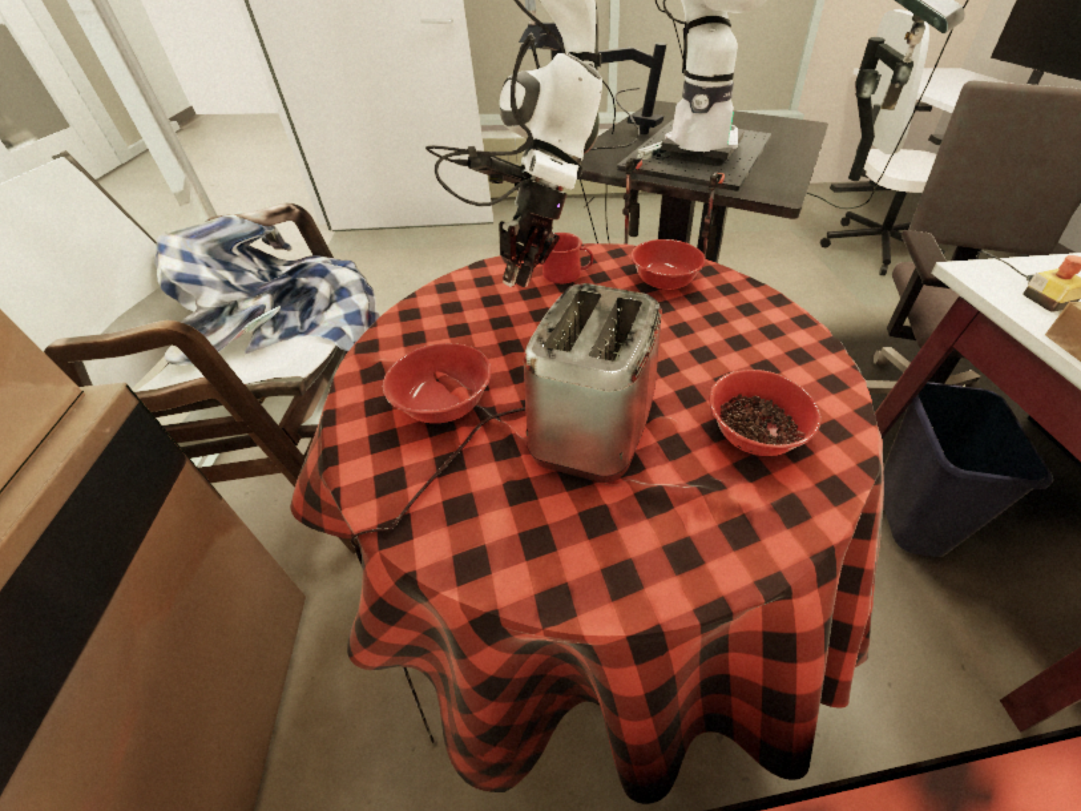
Quick check: width of the red bowl at (407,394), in cm? Leave out the unit.
16
